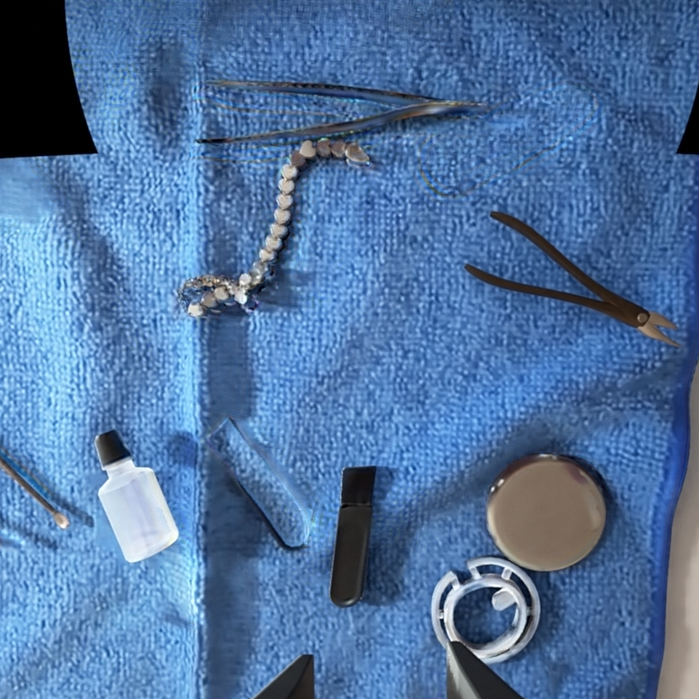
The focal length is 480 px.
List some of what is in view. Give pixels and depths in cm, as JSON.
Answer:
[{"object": "small brown pliers", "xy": [623, 307], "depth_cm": 15.0}, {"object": "metal tweezers", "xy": [368, 94], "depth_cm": 15.5}, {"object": "small black brush", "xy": [362, 489], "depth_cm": 16.3}, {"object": "small translucent bottle", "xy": [152, 523], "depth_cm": 16.0}, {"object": "heart bead bracelet", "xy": [285, 204], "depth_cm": 16.2}]

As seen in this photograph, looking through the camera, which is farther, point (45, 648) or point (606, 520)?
point (45, 648)

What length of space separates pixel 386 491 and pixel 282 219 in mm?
99

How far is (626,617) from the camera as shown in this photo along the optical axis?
0.163 metres

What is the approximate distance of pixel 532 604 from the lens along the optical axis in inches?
6.40

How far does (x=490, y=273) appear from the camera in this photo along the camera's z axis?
0.520 ft

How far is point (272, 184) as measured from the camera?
0.165m

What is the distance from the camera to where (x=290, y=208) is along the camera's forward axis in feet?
0.539

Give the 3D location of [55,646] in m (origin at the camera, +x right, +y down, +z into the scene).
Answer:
(-0.106, 0.108, 0.182)

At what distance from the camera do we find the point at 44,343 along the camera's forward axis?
17.5cm

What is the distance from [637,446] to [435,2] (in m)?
0.162

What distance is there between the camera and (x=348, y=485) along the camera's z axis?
6.44 inches

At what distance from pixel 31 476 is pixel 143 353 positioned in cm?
6.0

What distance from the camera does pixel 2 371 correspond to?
17.8 centimetres

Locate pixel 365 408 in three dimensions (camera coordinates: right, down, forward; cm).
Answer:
(0.6, 2.1, 16.7)

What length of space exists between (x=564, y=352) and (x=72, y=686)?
215 mm

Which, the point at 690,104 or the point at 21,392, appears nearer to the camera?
the point at 690,104
